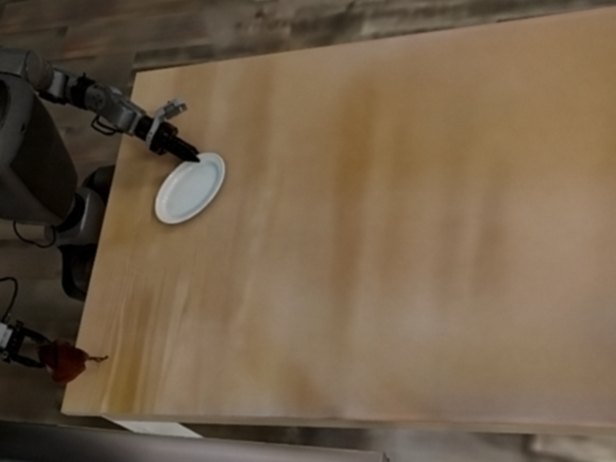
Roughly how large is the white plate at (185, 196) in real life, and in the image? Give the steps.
Real size ≈ 17.8 cm
Opposite edges: (159, 218), (220, 157)
Apparent size = sqrt((220 - 159)^2 + (218 - 157)^2) = 86 px
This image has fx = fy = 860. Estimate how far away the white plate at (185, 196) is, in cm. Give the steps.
Depth = focal length * real size / apparent size = 860 * 17.8 / 86 = 178.0 cm
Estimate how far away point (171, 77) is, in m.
1.902
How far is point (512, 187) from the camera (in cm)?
152.2
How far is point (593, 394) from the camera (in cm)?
134.9
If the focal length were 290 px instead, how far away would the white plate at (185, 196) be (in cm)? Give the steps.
Depth = focal length * real size / apparent size = 290 * 17.8 / 86 = 60.0 cm
